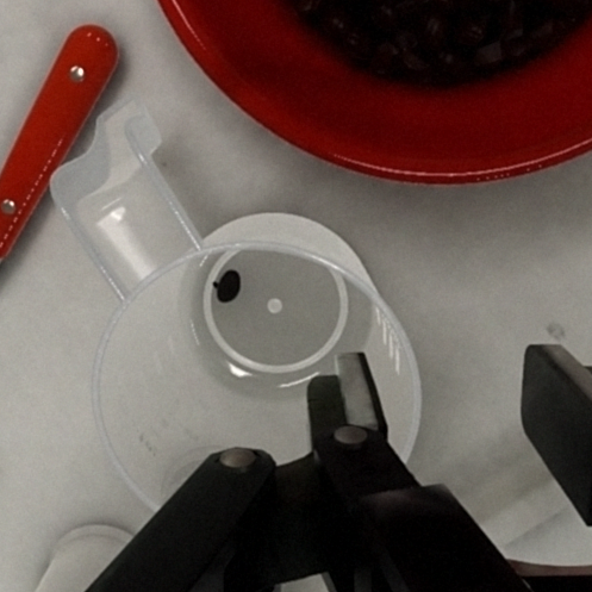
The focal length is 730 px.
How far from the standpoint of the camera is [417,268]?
0.256 m

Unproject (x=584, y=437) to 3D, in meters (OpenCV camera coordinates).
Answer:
(0.051, 0.025, 0.135)

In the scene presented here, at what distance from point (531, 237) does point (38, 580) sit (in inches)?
9.29

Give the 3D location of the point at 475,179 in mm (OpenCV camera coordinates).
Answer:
(46, -30, 191)

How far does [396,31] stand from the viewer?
218mm

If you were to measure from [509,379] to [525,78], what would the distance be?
0.349 feet

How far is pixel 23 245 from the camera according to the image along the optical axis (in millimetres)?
259

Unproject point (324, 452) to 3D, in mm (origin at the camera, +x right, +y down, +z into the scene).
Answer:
(4, 25, 118)

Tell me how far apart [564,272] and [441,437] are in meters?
0.074

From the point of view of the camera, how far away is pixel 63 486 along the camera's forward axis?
286 mm

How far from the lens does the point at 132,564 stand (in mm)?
93

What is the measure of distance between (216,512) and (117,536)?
7.96 inches

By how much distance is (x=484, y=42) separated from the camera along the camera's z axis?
0.224m

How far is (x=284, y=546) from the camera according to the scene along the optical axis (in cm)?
11.3

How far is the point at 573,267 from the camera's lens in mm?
254

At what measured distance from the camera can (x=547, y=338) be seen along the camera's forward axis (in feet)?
0.858
